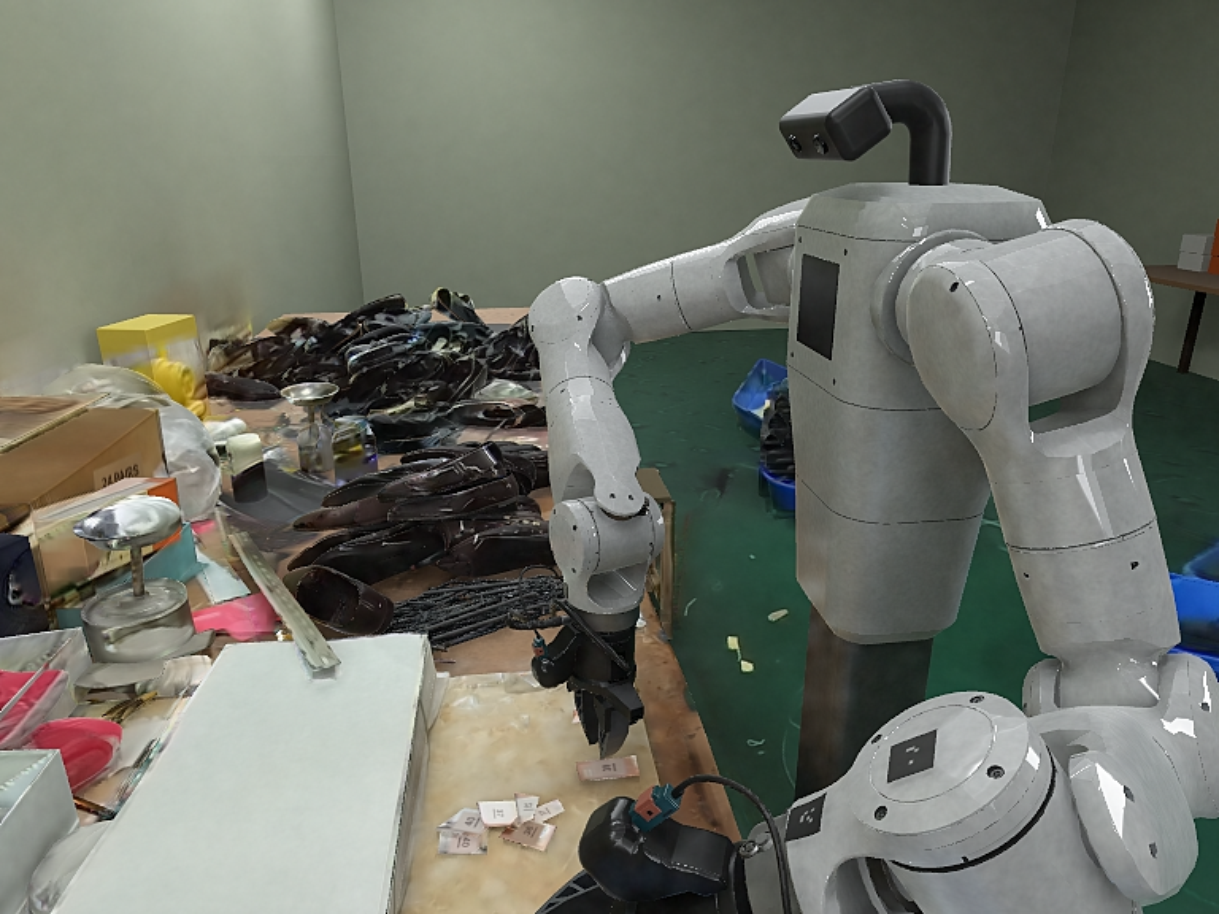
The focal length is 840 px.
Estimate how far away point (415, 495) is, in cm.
133.9
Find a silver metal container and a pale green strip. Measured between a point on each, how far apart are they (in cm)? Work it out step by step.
Silver metal container: pixel (145, 624), depth ≈ 110.7 cm
Pale green strip: pixel (300, 619), depth ≈ 115.7 cm
Offset across the image ≈ 18.6 cm
Depth offset = 115.7 − 110.7 = 5.0 cm
Distance = √(offset across the image² + depth offset²) = √(18.6² + 5.0²) = 19.3 cm
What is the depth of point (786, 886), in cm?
30.7
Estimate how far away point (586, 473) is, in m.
0.86
